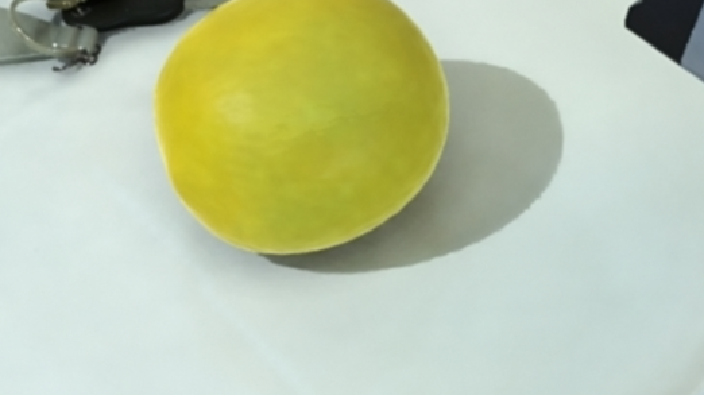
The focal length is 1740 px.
**how far apart the yellow lemon near (262,162) and the surface at (494,24)
Answer in meters. Roughly is fine.**
0.12 m

**distance camera the yellow lemon near (262,162)
Answer in meters. Roughly is fine.**
0.40 m

**Which is nearer to the camera, would you say: the surface at (622,283) or the surface at (494,24)?**
the surface at (622,283)

**Looking at this photo, what's the depth of the surface at (33,151), in meters? Roughly is fine.**
0.47 m

**What depth would a depth sensor at the camera report for the surface at (31,182), in meters? Roughly is fine.**
0.46 m

**From where this photo was taken, how far away is the surface at (173,239), in meters? Roughly is fine.**
0.45 m

**What's the depth to the surface at (221,70), in meters? Roughly is fine.**
0.41 m

**Can you tell how far the surface at (177,324) is from the camera, in meters? Roughly is fine.**
0.43 m

